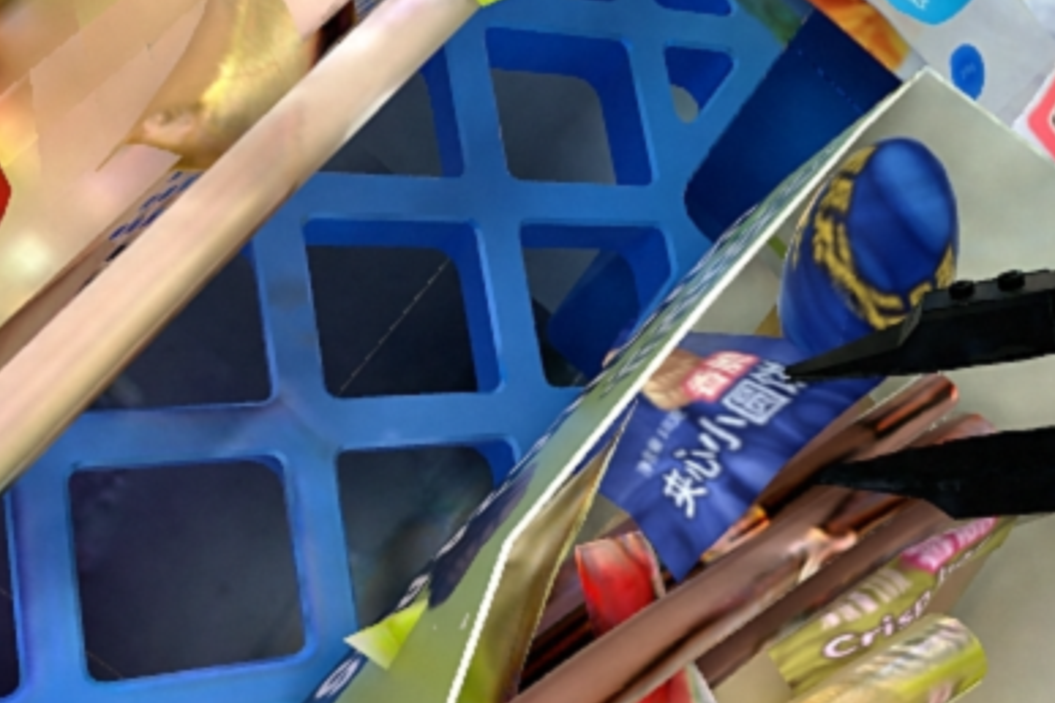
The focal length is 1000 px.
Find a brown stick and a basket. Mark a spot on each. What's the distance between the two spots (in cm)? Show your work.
Brown stick: at (631, 663), depth: about 21.6 cm
Basket: at (230, 194), depth: about 19.5 cm
Offset across the image: about 12.5 cm
Depth offset = 21.6 - 19.5 = 2.1 cm
Distance = sqrt(offset across the image^2 + depth offset^2) = sqrt(12.5^2 + 2.1^2) = 12.7 cm
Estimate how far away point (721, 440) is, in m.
0.273
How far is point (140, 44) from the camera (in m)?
0.207
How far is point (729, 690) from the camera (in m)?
0.279
